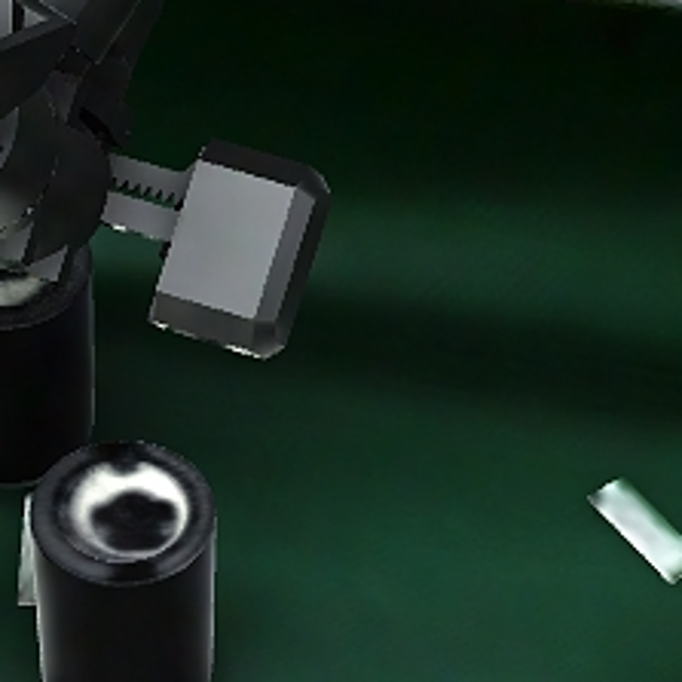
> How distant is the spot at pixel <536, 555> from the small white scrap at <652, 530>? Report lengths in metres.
Approx. 0.04m
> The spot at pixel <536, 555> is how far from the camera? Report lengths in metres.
Approx. 1.59m
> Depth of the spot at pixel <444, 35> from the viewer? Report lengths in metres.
Approx. 1.76m
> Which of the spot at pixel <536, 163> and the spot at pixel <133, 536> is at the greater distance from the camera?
The spot at pixel <536, 163>
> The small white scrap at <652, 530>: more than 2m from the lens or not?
Nope
